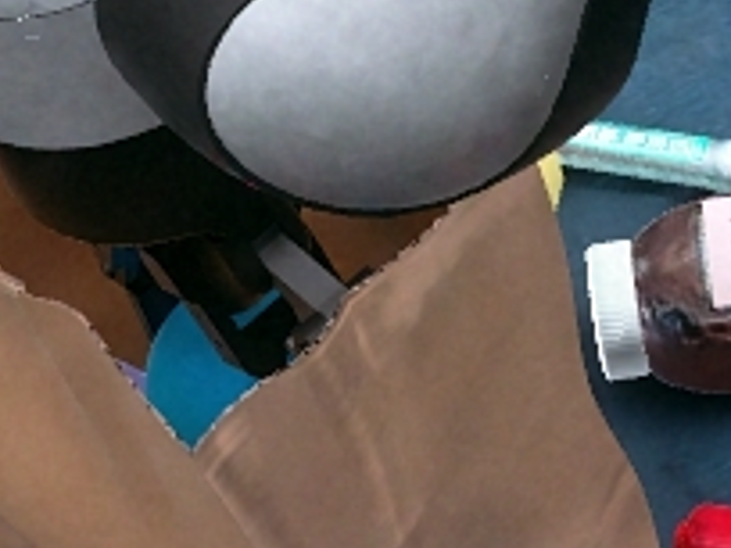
- Can you measure the point at <643, 134> to the point at <474, 277> in centimeters? Number only.
= 28.7
- Guess how far the point at <66, 510> is from the lens. I need it in centimeters. Number only.
= 92.1
- Estimate depth: the point at <696, 1>. I need it in centimeters. Number only.
= 114.6
- Camera-to-point at <37, 248> range in centimeters? Number only.
= 101.2
- Could you work out the distance between the point at <492, 367> and the point at <675, 381> in centimeters? Number only.
= 20.5
- is the point at <675, 381> closer than 60 cm to the camera
Reply YES or NO.
= NO
- How far are the point at <37, 248> and the point at <696, 1> from each other in centimeters? Number only.
= 26.1
